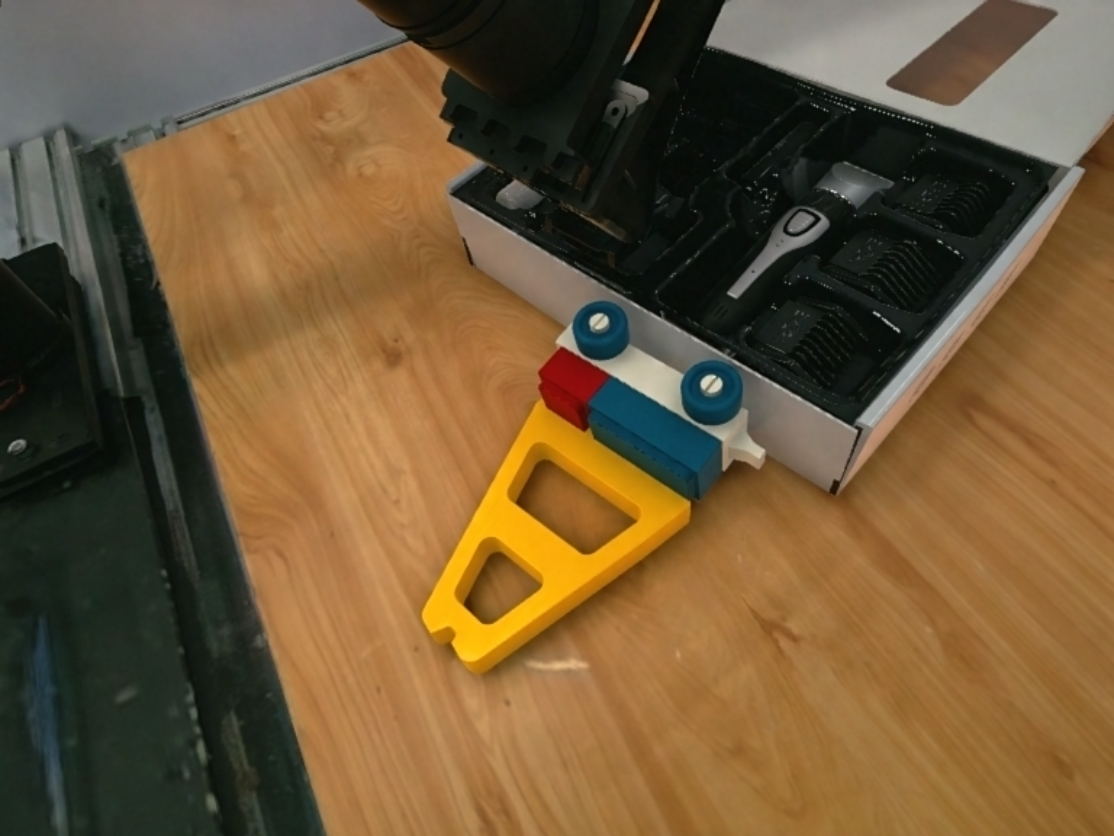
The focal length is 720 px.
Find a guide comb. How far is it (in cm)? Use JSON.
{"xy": [781, 333], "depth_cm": 35.0}
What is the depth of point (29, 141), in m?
0.63
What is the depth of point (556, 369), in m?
0.35
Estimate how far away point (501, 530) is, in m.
0.34
